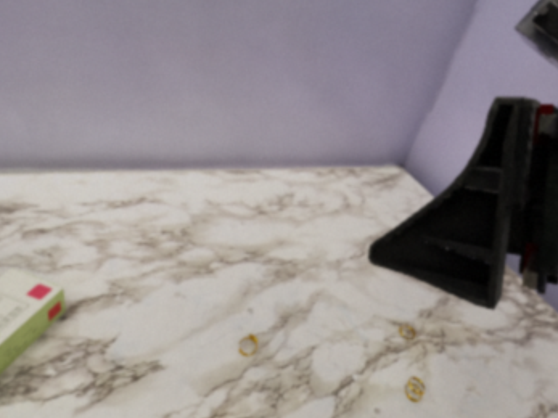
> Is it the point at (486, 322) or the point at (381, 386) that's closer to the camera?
point at (381, 386)
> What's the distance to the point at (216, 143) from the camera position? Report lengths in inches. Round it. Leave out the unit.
25
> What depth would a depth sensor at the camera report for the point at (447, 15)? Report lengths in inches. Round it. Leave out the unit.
25
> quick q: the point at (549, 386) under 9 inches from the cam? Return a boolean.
False
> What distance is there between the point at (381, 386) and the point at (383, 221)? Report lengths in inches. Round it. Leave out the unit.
12
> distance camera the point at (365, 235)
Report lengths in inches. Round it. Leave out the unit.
24
